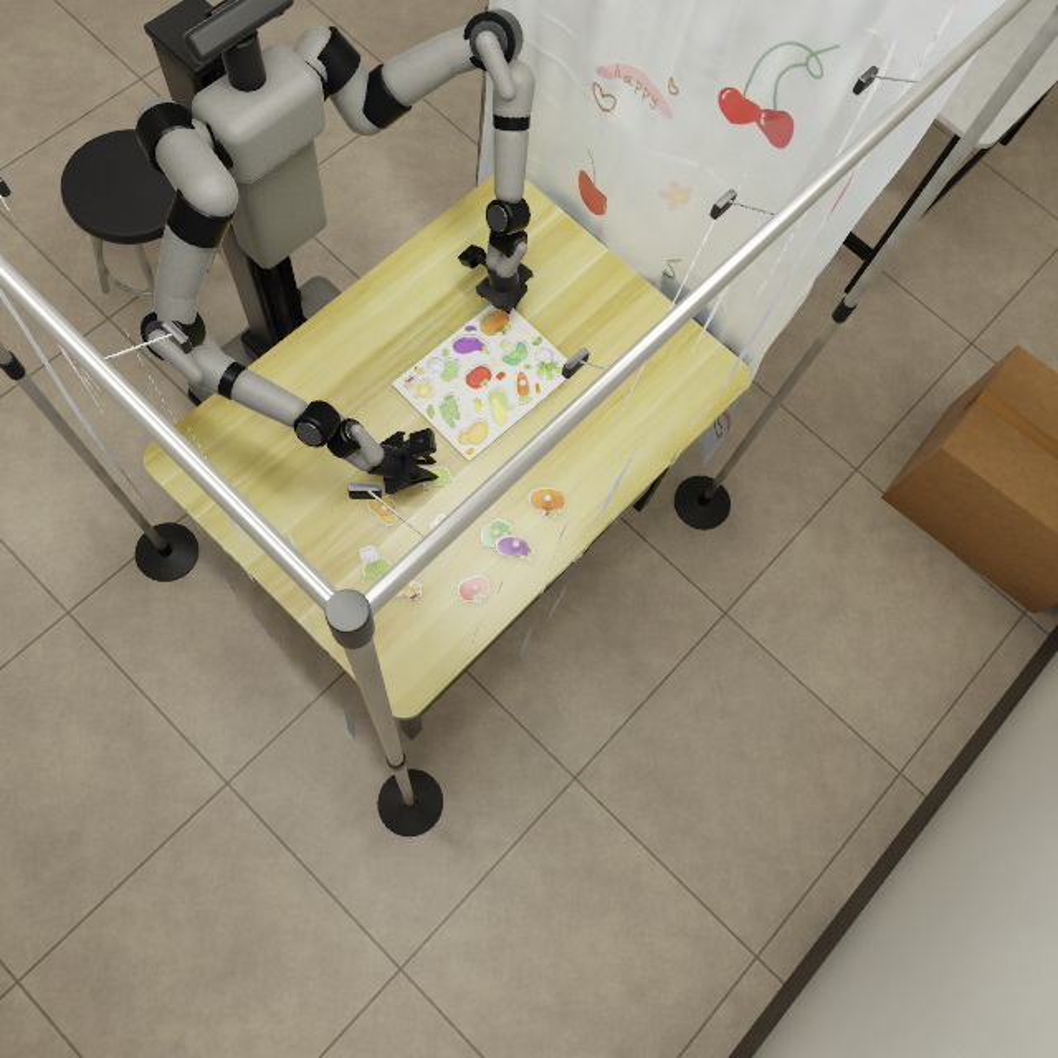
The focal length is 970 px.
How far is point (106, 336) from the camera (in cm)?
271.0
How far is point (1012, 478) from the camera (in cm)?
242.6
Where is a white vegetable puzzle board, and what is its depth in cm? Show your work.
Position in the image: (478, 409)
Edge pixels: (429, 423), (537, 332)
Size in the image = sqrt((537 - 429)**2 + (423 - 332)**2) = 141 px
True size ~ 29.6 cm
Depth = focal length * true size / size in the image = 970 * 29.6 / 141 = 203.6 cm
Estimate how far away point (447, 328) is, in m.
1.973
